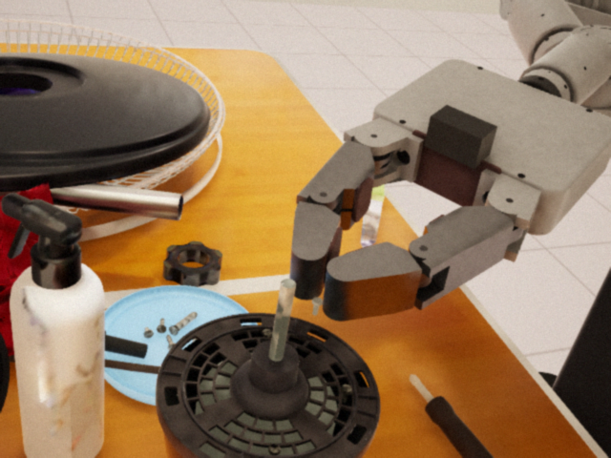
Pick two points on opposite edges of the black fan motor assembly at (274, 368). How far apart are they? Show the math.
Real span ~ 12.4 cm
Endpoints: (159, 368), (369, 368)
Apparent span = 369 - 159 = 210 px
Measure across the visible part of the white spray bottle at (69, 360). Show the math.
Real span ~ 4.8 cm
Endpoints: (15, 360), (104, 360)
Apparent span = 104 - 15 = 89 px
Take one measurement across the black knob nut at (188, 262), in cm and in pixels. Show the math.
Real span ~ 4.9 cm
Endpoints: (165, 260), (221, 267)
Apparent span = sqrt((221 - 165)**2 + (267 - 260)**2) = 56 px
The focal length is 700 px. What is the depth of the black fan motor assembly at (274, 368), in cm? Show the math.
Depth = focal length * real span / apparent span = 700 * 12.4 / 210 = 41.3 cm
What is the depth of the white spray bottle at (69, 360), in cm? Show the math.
Depth = focal length * real span / apparent span = 700 * 4.8 / 89 = 37.8 cm
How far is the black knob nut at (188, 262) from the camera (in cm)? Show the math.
Depth = focal length * real span / apparent span = 700 * 4.9 / 56 = 61.3 cm
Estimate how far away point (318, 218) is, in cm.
43.1
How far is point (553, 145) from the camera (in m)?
0.505
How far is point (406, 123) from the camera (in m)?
0.515
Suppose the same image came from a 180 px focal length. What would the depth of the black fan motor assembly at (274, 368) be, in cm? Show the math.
Depth = focal length * real span / apparent span = 180 * 12.4 / 210 = 10.6 cm
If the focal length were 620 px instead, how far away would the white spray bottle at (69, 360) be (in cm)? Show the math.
Depth = focal length * real span / apparent span = 620 * 4.8 / 89 = 33.4 cm
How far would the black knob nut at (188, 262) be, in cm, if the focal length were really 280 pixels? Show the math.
Depth = focal length * real span / apparent span = 280 * 4.9 / 56 = 24.5 cm
